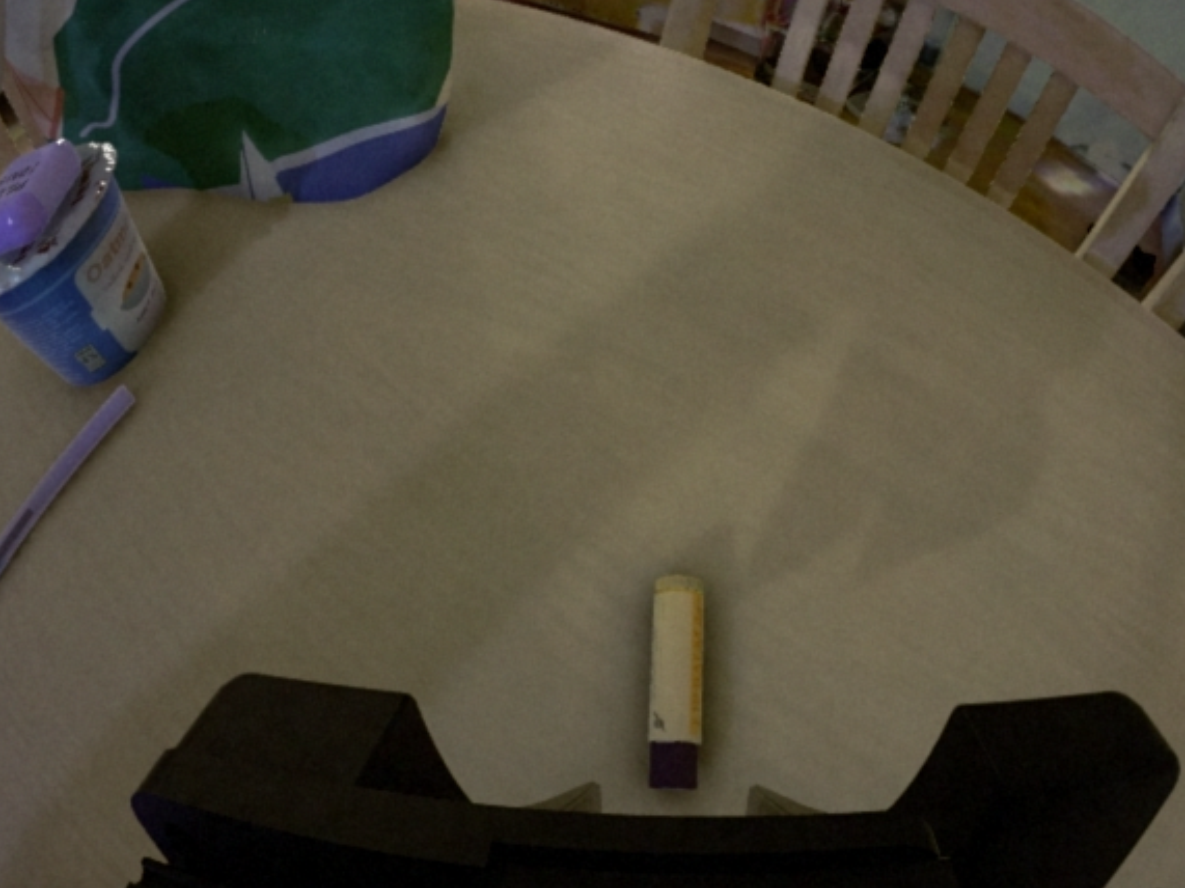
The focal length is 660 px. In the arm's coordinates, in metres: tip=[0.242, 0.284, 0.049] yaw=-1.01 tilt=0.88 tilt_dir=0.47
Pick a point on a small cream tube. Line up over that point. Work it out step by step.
Small cream tube: at (685, 656)
Where the gripper would land: (657, 796)
Error right in the image ≈ 0.007 m
Error up in the image ≈ 0.043 m
Image right, in the arm's axes = (cos(yaw), sin(yaw)) = (cos(-1.01), sin(-1.01)) = (0.532, -0.847)
Image up, in the arm's axes = (-sin(yaw), cos(yaw)) = (0.847, 0.532)
Move = error right × image right + error up × image up = 0.007 × (0.532, -0.847) + 0.043 × (0.847, 0.532) = (0.040, 0.017) m
Target = tip + move = (0.242, 0.284) + (0.040, 0.017) = (0.282, 0.301) m
Length of the move = √(0.040² + 0.017²) = 0.043 m
Already lined up (within 0.02 m)? 0.043 ≥ 0.02, so no
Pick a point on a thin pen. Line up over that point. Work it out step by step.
Thin pen: at (111, 418)
Where the gripper would land: (657, 796)
Error right in the image ≈ -0.251 m
Error up in the image ≈ 0.122 m
Image right, in the arm's axes = (cos(yaw), sin(yaw)) = (cos(-1.01), sin(-1.01)) = (0.532, -0.847)
Image up, in the arm's axes = (-sin(yaw), cos(yaw)) = (0.847, 0.532)
Move = error right × image right + error up × image up = -0.251 × (0.532, -0.847) + 0.122 × (0.847, 0.532) = (-0.030, 0.278) m
Target = tip + move = (0.242, 0.284) + (-0.030, 0.278) = (0.212, 0.562) m
Length of the move = √((-0.030)² + 0.278²) = 0.280 m
Already lined up (within 0.02 m)? 0.280 ≥ 0.02, so no
